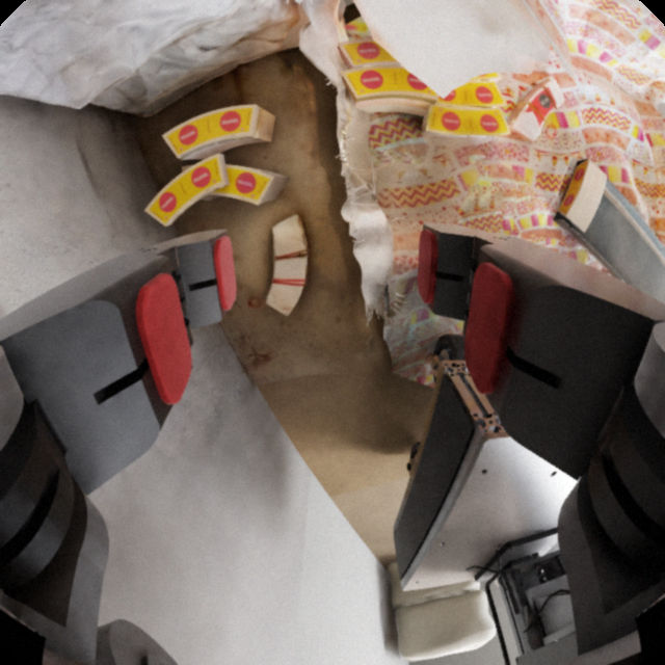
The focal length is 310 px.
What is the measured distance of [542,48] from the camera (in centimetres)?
26.0

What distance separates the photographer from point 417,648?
758mm

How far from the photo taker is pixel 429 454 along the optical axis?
1.598ft

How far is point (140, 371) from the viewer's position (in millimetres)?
66

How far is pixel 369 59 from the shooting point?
0.361m

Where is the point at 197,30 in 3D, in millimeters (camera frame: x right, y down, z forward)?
(-201, -451, 277)

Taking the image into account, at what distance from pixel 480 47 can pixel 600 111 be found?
49.3 centimetres

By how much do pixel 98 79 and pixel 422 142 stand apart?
22.42 inches

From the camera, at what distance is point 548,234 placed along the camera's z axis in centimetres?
59.8

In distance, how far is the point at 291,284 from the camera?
0.599m

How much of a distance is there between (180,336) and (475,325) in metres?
0.088

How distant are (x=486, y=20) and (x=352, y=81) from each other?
26.2 cm

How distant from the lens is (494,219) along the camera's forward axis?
1.938 ft

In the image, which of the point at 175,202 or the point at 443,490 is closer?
the point at 443,490

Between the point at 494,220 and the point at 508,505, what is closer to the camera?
the point at 508,505

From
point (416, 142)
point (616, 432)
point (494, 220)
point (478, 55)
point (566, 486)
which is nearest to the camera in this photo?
point (616, 432)

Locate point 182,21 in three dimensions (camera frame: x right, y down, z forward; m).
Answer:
(-0.187, -0.388, 0.215)

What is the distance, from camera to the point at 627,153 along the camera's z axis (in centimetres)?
47.6

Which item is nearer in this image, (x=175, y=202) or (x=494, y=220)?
(x=175, y=202)

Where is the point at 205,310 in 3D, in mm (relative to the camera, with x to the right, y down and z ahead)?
(-57, -10, 131)

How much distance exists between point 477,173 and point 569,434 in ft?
2.190

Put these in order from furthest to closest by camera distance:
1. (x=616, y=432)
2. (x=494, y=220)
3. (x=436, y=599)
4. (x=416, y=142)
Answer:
(x=436, y=599) > (x=494, y=220) > (x=416, y=142) > (x=616, y=432)

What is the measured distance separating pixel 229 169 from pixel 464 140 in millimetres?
474
